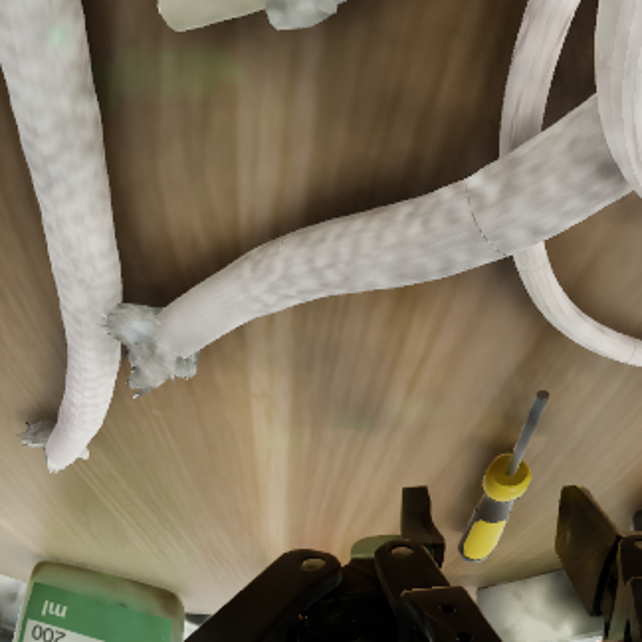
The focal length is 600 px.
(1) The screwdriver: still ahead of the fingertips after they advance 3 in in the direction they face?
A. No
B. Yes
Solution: A
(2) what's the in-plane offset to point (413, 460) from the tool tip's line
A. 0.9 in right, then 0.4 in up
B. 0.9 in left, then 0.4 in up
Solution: B
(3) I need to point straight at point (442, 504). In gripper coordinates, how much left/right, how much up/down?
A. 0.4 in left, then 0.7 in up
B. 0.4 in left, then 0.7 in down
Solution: B
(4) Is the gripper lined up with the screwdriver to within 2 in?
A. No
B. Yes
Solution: B
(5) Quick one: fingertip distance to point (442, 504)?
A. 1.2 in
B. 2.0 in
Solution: B
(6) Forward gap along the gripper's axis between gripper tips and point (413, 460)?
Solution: 0.8 in
